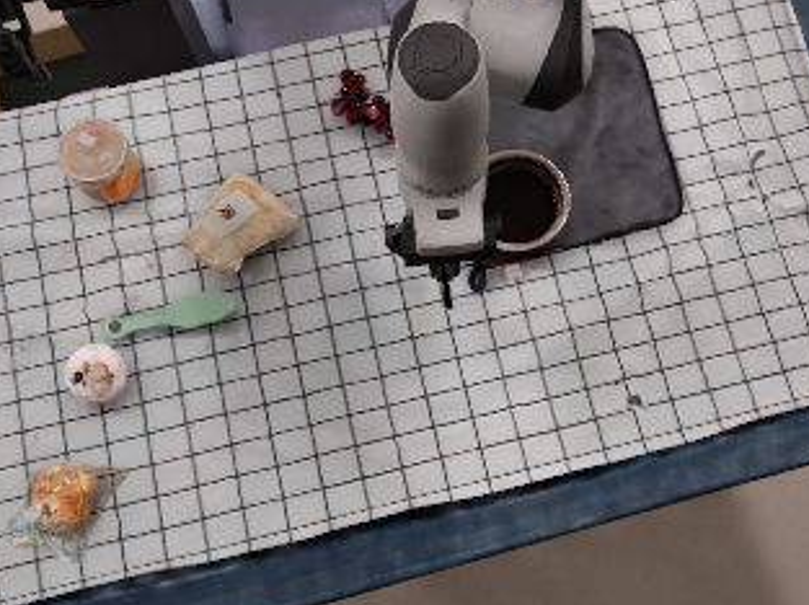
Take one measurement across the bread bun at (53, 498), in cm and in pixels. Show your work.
Real size ≈ 8.8 cm
Edge pixels: (26, 484), (97, 520)
Size in pixels = √((97 - 26)² + (520 - 484)²) = 80 px
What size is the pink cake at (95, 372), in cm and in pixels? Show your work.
Real size ≈ 6.8 cm
Edge pixels: (65, 372), (126, 372)
Size in pixels = 126 - 65 = 61 px
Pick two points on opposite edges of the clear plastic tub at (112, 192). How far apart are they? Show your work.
Real size ≈ 7.3 cm
Edge pixels: (90, 198), (139, 164)
Size in pixels = √((139 - 90)² + (198 - 164)²) = 60 px
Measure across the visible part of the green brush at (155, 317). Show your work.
Real size ≈ 16.7 cm
Edge pixels: (101, 329), (233, 302)
Size in pixels = √((233 - 101)² + (329 - 302)²) = 135 px
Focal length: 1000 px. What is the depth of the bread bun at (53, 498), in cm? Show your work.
Depth = focal length × real size / size in pixels = 1000 × 8.8 / 80 = 110.0 cm
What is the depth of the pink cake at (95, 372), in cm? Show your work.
Depth = focal length × real size / size in pixels = 1000 × 6.8 / 61 = 111.5 cm
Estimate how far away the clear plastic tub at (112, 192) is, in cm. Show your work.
Depth = focal length × real size / size in pixels = 1000 × 7.3 / 60 = 121.7 cm
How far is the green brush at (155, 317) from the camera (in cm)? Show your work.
Depth = focal length × real size / size in pixels = 1000 × 16.7 / 135 = 123.7 cm
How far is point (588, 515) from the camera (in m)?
1.166
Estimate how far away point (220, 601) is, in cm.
114.1
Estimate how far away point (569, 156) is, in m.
1.274
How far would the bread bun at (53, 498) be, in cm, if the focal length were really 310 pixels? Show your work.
Depth = focal length × real size / size in pixels = 310 × 8.8 / 80 = 34.1 cm
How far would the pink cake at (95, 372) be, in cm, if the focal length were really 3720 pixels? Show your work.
Depth = focal length × real size / size in pixels = 3720 × 6.8 / 61 = 414.7 cm
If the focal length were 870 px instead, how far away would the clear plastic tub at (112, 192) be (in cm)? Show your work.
Depth = focal length × real size / size in pixels = 870 × 7.3 / 60 = 105.8 cm
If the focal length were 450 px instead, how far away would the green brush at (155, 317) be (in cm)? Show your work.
Depth = focal length × real size / size in pixels = 450 × 16.7 / 135 = 55.7 cm
